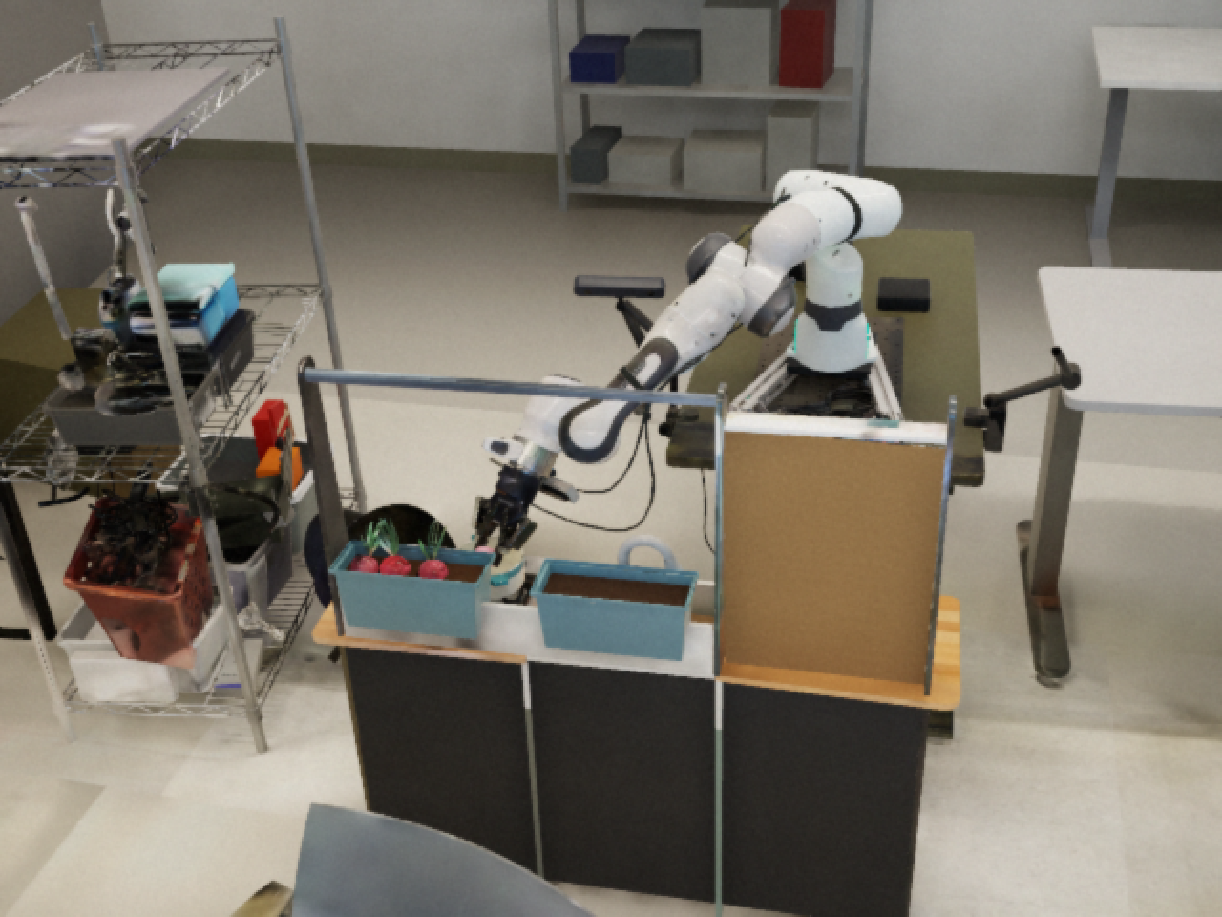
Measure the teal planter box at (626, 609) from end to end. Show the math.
Actual size ≈ 25.1 cm
Opposite edges: (536, 601), (691, 616)
Size in pixels = √((691 - 536)² + (616 - 601)²) = 156 px
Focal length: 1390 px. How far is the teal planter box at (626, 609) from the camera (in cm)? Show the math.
Distance = focal length · actual size / size in pixels = 1390 · 25.1 / 156 = 223.6 cm
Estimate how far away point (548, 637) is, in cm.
228.5
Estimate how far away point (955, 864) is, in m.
2.673
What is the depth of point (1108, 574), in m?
3.470
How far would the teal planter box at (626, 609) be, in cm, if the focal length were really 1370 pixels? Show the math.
Distance = focal length · actual size / size in pixels = 1370 · 25.1 / 156 = 220.4 cm
